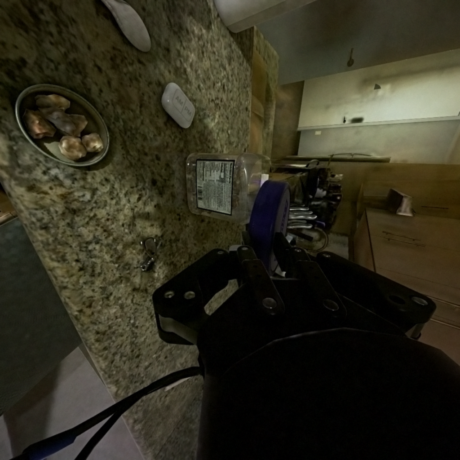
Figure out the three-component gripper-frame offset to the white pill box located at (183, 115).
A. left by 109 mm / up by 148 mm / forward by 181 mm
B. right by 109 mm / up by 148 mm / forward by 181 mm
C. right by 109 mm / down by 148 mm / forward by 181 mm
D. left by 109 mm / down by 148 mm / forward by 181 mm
A. left by 109 mm / up by 148 mm / forward by 181 mm
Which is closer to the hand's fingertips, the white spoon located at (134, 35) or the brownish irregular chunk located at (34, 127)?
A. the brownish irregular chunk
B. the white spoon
A. the brownish irregular chunk
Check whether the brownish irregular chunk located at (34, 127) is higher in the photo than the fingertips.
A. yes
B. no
A. yes
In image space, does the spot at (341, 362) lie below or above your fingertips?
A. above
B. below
B. below
